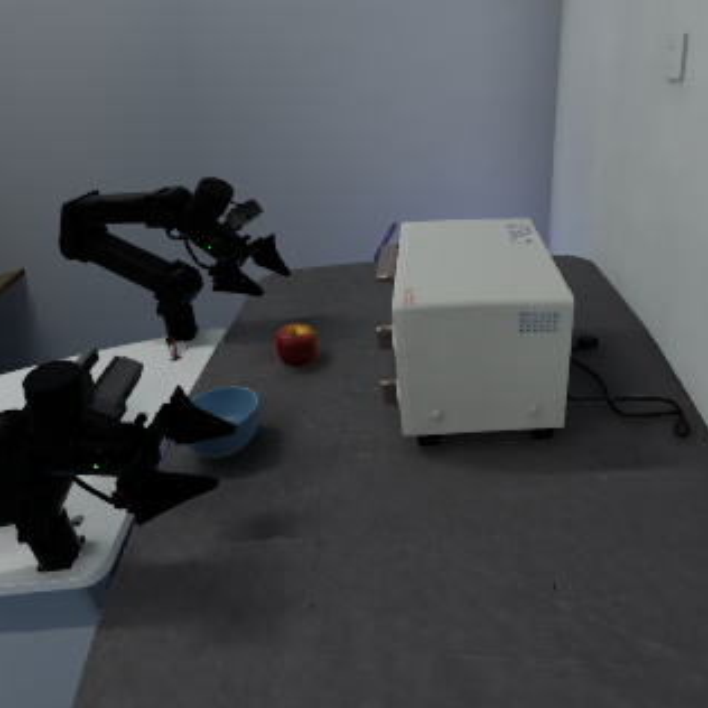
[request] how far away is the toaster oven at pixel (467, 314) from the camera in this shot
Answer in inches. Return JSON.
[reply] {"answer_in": 27.9}
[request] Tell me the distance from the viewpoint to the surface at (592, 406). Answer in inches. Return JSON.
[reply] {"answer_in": 33.4}
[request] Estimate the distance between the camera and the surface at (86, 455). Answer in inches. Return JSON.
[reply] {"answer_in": 24.5}
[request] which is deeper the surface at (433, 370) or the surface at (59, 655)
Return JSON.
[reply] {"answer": "surface at (59, 655)"}
